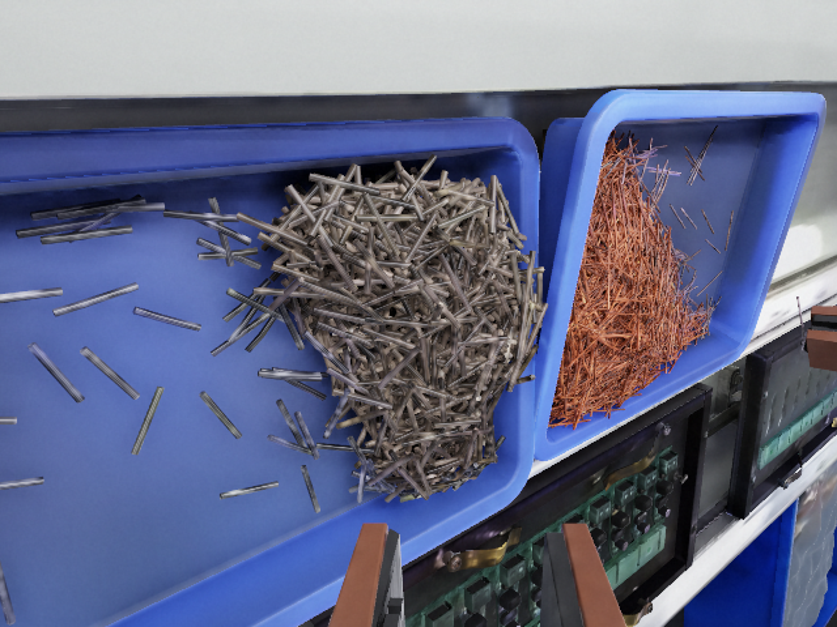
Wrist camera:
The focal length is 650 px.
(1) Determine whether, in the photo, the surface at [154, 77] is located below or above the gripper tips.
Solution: The surface at [154, 77] appears above the gripper tips in the photo.
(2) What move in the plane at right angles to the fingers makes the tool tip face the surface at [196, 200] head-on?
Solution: Roughly 89 mm left and 46 mm up.
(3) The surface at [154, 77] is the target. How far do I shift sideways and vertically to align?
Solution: Move 148 mm left and 82 mm up.
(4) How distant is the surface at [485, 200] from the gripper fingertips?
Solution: approx 160 mm
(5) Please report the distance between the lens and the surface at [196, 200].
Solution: 211 mm or so.
